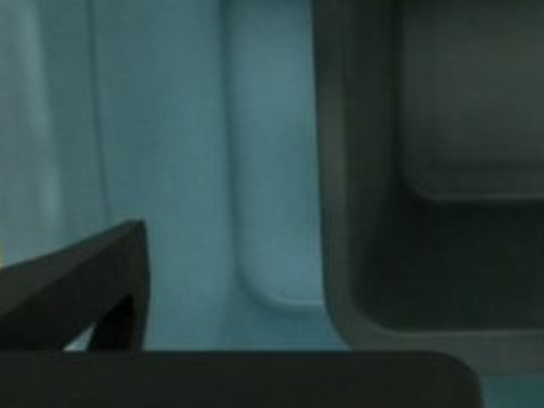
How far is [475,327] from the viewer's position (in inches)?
15.03

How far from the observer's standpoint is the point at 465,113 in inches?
15.89

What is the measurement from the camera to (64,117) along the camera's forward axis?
0.24 metres

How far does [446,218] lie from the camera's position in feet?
1.37

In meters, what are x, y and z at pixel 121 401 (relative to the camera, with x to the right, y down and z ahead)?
(-0.015, 0.019, 0.119)

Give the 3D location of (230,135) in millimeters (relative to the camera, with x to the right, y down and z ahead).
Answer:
(-14, -24, 414)

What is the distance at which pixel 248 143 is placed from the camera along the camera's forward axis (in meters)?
0.42

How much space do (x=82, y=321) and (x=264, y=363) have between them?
4.8cm

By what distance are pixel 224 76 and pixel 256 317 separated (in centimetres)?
9.2

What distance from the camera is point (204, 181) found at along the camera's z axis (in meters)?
0.38

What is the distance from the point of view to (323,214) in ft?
1.19

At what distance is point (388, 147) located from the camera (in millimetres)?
403

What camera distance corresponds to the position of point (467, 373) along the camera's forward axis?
121 millimetres

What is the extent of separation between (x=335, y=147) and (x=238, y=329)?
100mm

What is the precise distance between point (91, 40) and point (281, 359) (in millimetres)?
148

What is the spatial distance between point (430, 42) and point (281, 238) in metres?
0.09

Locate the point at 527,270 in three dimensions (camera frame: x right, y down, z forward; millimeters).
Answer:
(86, 22, 397)
